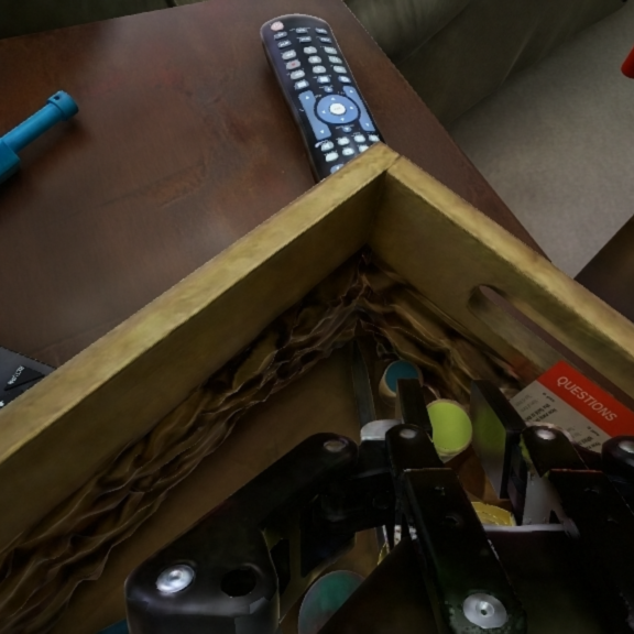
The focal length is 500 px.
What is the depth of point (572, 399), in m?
0.176
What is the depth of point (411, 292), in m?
0.208
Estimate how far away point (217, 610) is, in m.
0.073
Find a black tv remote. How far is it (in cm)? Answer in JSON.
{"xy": [297, 50], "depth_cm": 32.7}
